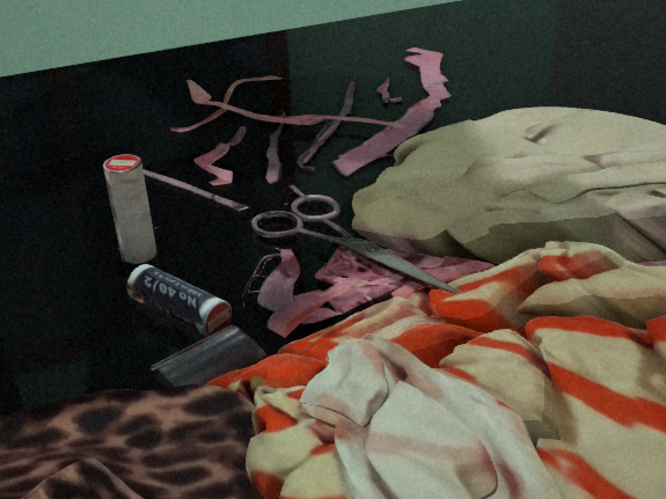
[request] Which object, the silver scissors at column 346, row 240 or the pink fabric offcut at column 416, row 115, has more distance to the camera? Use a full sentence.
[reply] When the silver scissors at column 346, row 240 and the pink fabric offcut at column 416, row 115 are compared by camera distance, the farther is the pink fabric offcut.
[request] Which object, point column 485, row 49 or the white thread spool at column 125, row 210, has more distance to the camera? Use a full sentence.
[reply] When point column 485, row 49 and the white thread spool at column 125, row 210 are compared by camera distance, the farther is point column 485, row 49.
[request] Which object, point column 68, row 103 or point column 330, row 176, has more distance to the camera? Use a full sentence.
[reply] When point column 68, row 103 and point column 330, row 176 are compared by camera distance, the farther is point column 68, row 103.
